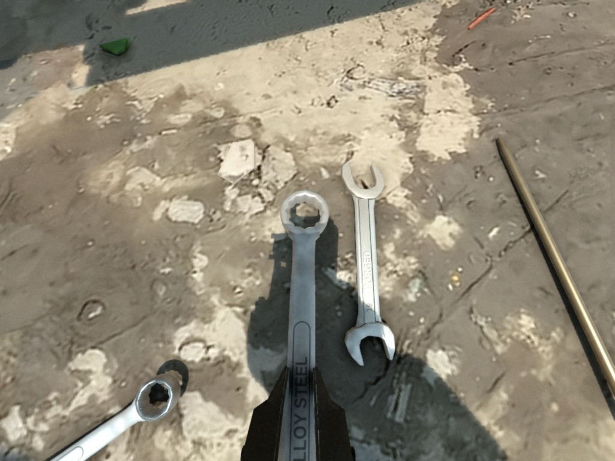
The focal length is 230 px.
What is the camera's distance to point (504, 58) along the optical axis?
0.250 metres

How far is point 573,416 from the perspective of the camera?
163mm

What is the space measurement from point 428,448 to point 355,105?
297 millimetres

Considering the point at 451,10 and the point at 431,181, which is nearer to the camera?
the point at 431,181

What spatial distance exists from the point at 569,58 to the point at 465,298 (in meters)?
0.299

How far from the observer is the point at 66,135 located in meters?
0.230

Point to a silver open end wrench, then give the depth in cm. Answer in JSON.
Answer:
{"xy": [365, 226], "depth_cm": 19.4}

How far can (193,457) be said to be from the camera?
0.523ft

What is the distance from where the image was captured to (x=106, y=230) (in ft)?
0.668

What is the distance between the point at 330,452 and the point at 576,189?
0.297m

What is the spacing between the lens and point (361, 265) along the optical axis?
0.610 feet

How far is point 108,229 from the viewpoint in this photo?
8.02 inches

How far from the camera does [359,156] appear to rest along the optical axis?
22.0 cm

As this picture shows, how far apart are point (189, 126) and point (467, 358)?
32.3 cm

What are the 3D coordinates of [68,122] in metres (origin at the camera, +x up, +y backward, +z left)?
(0.113, -0.234, 0.249)

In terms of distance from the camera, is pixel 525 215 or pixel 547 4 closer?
pixel 525 215

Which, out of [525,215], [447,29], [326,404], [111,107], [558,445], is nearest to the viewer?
[326,404]

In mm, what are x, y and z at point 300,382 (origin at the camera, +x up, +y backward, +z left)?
(-82, -121, 4)

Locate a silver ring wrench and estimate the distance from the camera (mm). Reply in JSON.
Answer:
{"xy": [110, 430], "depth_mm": 158}
